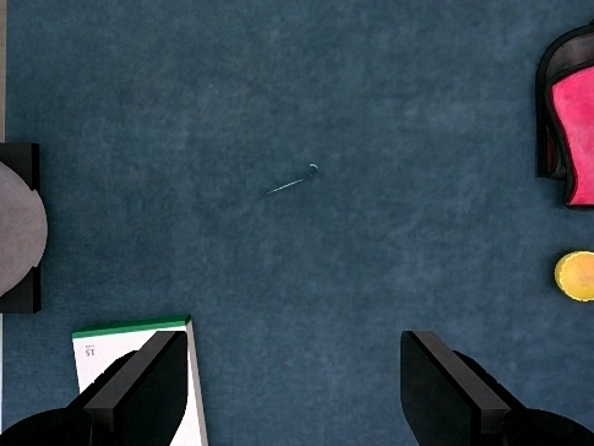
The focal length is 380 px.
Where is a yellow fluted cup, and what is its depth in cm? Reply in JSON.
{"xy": [570, 271], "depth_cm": 37.3}
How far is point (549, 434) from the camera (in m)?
0.05
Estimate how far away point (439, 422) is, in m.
0.07
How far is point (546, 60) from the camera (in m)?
0.36
